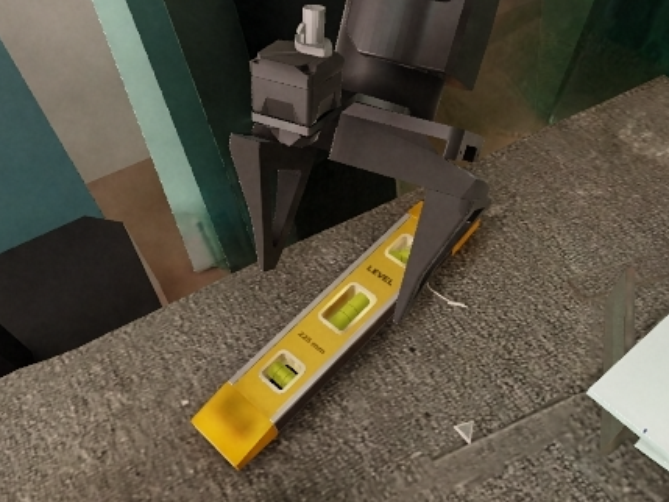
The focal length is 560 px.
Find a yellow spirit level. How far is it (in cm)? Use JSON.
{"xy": [245, 409], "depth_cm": 31.3}
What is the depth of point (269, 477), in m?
0.308
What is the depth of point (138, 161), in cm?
155.6
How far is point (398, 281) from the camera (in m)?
0.350
